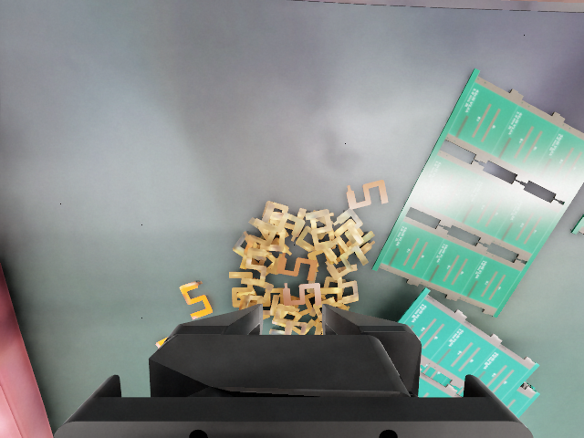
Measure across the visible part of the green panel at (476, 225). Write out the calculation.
Actual size ≈ 14.3 cm
Endpoints: (443, 292), (537, 108)
Size in pixels = √((537 - 443)² + (292 - 108)²) = 207 px
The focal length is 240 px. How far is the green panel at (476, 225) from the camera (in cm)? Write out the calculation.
Distance from the camera = focal length × actual size / size in pixels = 240 × 14.3 / 207 = 16.6 cm
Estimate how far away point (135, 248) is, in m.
0.169
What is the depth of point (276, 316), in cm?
18.1
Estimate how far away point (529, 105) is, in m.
0.161
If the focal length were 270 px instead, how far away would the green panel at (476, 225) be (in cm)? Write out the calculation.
Distance from the camera = focal length × actual size / size in pixels = 270 × 14.3 / 207 = 18.7 cm
